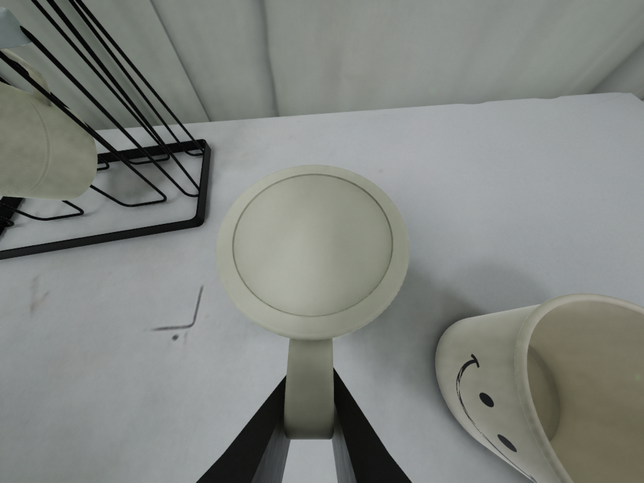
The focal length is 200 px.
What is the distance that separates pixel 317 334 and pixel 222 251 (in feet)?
0.159

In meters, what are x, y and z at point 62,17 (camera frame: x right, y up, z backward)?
(-0.147, 0.127, -0.112)

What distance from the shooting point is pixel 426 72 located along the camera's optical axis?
0.270 meters

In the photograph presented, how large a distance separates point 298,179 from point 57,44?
366 mm

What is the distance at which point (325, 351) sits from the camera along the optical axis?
66 mm

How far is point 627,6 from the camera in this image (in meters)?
0.219

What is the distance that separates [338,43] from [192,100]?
211 mm

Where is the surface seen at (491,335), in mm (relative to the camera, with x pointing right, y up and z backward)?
(95, -53, -111)

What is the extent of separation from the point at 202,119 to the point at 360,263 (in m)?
0.362

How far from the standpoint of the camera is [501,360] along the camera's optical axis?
0.096m

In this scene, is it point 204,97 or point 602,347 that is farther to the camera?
point 204,97

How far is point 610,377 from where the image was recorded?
0.388 ft

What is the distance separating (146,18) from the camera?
0.688 feet

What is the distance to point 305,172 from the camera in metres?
0.098

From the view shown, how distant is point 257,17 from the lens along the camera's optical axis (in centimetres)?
21.4

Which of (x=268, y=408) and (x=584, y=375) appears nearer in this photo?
(x=268, y=408)

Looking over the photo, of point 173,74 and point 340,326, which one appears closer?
point 340,326
